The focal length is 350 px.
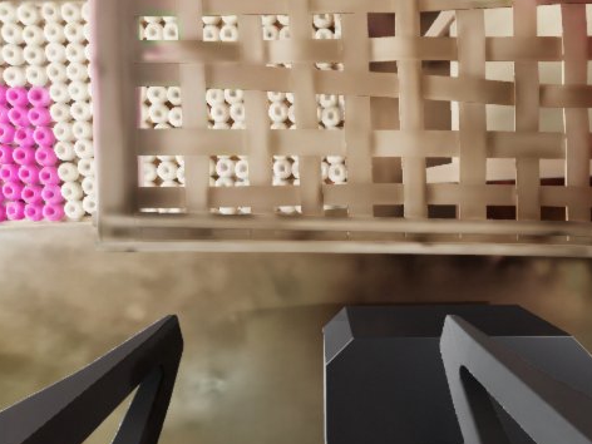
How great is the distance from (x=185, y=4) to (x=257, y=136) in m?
0.108

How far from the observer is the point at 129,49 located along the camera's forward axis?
25.7 cm

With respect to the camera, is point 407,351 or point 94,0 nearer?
point 94,0

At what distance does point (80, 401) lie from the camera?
6.9cm

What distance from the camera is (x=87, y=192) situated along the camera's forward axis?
1009mm

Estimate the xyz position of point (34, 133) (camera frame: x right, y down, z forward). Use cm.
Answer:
(-71.6, -24.5, 99.8)

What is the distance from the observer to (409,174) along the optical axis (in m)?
0.257

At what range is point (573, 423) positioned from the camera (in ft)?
0.184

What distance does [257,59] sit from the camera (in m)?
0.257

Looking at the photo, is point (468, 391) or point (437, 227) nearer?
point (468, 391)

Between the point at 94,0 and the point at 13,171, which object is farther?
the point at 13,171

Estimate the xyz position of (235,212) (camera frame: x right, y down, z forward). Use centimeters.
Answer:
(-16.8, -2.7, 99.9)

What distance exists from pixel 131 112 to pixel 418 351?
73.0cm

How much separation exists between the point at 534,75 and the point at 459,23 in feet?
0.224

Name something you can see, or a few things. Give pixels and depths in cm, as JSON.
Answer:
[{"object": "lattice tray", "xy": [124, 176], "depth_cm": 25.9}]

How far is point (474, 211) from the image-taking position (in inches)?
10.12

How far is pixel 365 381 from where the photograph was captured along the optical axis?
76.6 cm

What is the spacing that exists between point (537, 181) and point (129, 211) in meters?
0.306
